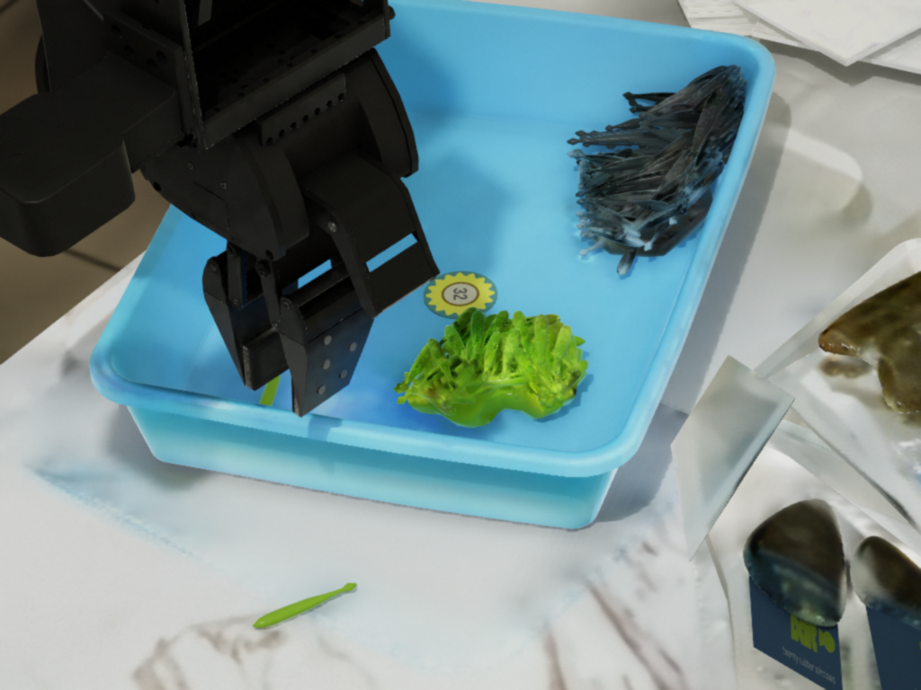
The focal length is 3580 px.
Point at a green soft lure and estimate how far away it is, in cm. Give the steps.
Pixel: (280, 613)
Endpoints: (253, 626), (356, 584)
Span in pixels = √((356 - 253)² + (626 - 584)²) = 111 px
Real span ≈ 4.6 cm
Distance from the camera = focal length × real span / span in pixels = 3580 × 4.6 / 111 = 148.4 cm
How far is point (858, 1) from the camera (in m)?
1.688
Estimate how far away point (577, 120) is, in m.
1.652
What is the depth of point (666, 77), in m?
1.631
